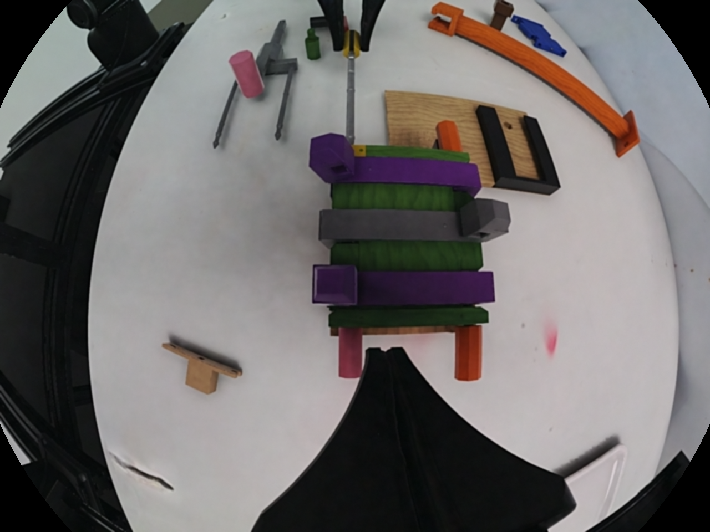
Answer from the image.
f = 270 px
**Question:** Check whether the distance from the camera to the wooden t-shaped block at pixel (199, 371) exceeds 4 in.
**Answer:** yes

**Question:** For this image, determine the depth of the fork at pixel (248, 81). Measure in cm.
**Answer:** 16.1

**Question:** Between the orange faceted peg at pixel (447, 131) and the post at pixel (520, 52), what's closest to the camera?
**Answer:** orange faceted peg

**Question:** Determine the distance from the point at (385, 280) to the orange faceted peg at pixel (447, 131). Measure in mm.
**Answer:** 88

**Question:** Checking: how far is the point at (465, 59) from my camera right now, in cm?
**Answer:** 22.2

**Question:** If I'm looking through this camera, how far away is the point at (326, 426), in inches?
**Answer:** 6.0

